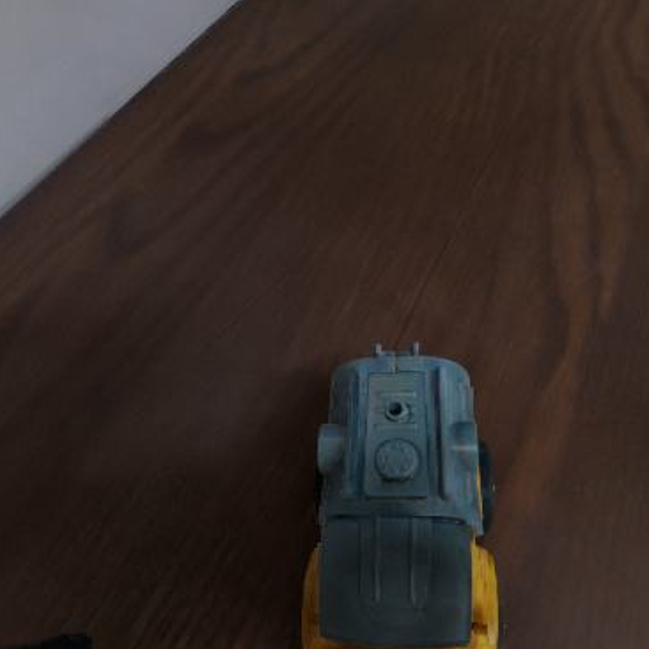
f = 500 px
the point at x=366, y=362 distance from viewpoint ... 158 mm.
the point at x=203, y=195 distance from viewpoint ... 313 mm.
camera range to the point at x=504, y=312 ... 234 mm.
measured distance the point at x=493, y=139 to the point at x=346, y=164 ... 91 mm.
